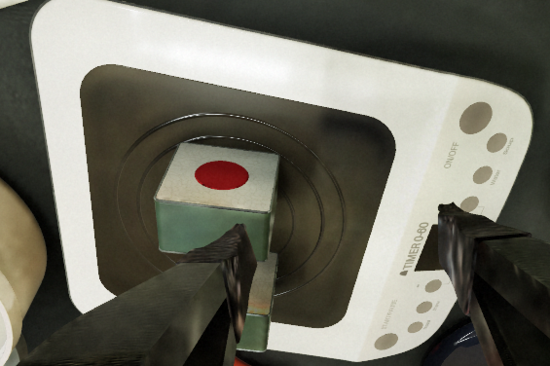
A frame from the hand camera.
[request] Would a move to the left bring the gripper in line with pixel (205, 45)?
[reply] yep
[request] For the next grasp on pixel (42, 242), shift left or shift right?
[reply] Left, as far as I can tell.
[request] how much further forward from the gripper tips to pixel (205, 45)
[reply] 6.0 cm more.
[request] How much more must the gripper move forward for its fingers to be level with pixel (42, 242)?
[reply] Pixel (42, 242): 8.7 cm.
